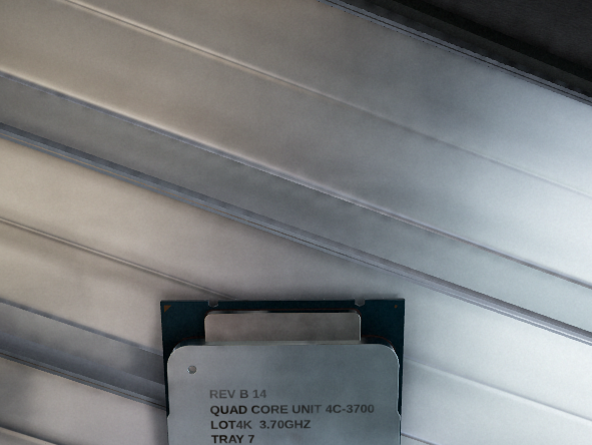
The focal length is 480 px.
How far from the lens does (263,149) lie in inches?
3.36

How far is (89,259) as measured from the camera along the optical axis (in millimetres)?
88

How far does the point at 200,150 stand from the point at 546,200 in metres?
0.064

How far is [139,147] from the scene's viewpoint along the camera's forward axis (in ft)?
0.298

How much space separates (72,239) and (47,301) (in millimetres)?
13

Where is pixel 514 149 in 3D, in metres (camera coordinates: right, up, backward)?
(0.039, 0.013, -0.086)

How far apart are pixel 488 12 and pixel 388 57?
17 millimetres

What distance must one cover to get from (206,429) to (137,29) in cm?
7.2

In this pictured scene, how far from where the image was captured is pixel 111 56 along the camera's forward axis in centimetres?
8.3

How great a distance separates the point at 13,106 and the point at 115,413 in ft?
0.202

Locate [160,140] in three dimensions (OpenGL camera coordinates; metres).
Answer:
(-0.026, 0.015, -0.091)

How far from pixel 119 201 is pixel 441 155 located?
0.058 m

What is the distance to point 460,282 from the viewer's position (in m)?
0.095

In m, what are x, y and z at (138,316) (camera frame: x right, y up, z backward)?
(-0.030, -0.018, -0.089)

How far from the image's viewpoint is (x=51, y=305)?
8.9 cm

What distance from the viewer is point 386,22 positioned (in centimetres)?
8.3

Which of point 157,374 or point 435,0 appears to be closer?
point 435,0

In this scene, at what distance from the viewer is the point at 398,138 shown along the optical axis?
0.085 meters

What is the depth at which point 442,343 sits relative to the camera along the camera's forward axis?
3.57 inches
